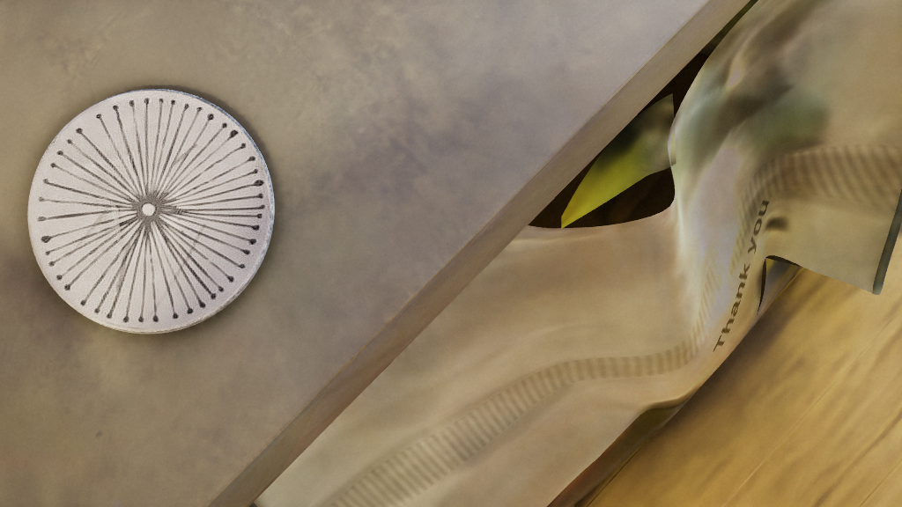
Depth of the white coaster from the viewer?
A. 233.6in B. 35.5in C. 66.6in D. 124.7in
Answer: B.
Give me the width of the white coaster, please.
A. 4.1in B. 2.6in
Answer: A.
